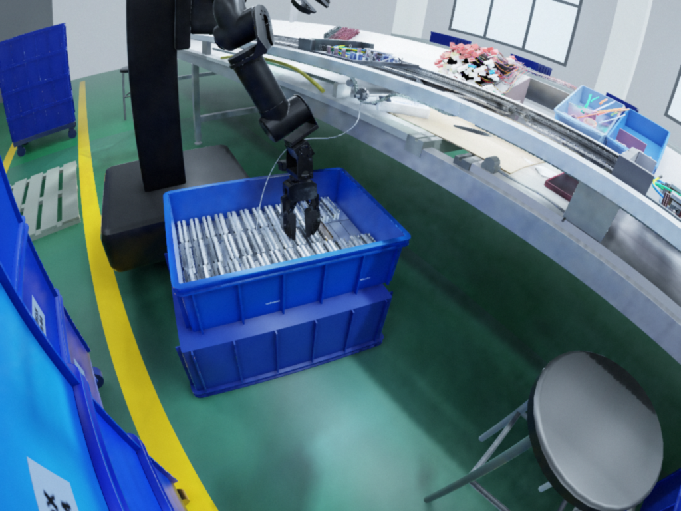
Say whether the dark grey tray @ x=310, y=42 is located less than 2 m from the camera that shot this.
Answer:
Yes.
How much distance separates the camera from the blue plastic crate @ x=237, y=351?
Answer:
Roughly 0.786 m.
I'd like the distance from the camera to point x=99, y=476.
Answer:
It's roughly 0.215 m from the lens.
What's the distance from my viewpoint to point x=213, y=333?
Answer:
I'd estimate 0.782 m.
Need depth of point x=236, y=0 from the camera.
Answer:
Depth: 0.602 m.
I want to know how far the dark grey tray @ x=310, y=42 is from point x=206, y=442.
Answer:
Straight line: 1.228 m.
